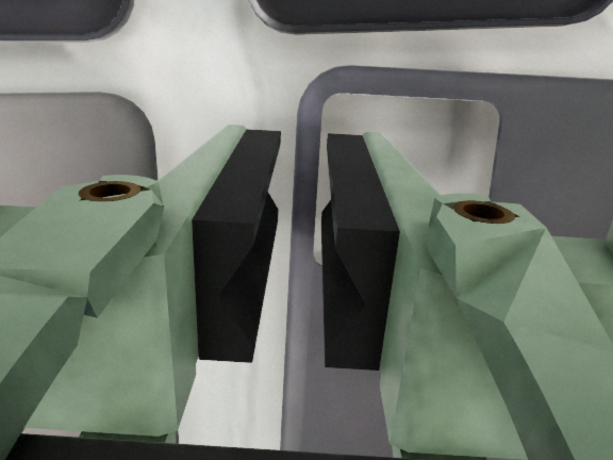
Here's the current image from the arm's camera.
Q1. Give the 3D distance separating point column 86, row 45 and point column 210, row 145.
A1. That's roughly 5 centimetres.

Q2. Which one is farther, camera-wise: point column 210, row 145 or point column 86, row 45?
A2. Point column 86, row 45.

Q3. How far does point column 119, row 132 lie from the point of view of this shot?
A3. Somewhere near 10 centimetres.

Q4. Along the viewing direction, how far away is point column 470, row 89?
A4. Somewhere near 10 centimetres.

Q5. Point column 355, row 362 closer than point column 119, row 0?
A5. Yes.

